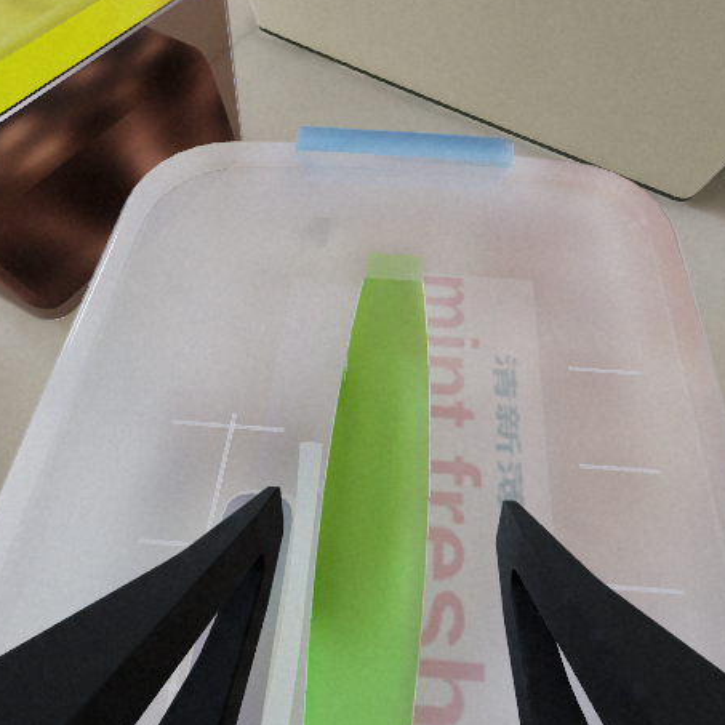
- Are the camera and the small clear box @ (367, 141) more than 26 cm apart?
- No
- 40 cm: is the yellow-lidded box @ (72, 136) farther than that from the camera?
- No
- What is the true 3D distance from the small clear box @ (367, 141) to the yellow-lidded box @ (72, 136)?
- 19.3 cm
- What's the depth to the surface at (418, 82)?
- 42.9 cm
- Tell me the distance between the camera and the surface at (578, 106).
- 35.6 cm
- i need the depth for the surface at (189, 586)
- 6.7 cm
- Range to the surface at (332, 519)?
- 11.5 cm
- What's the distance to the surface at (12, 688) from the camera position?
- 4.9 cm
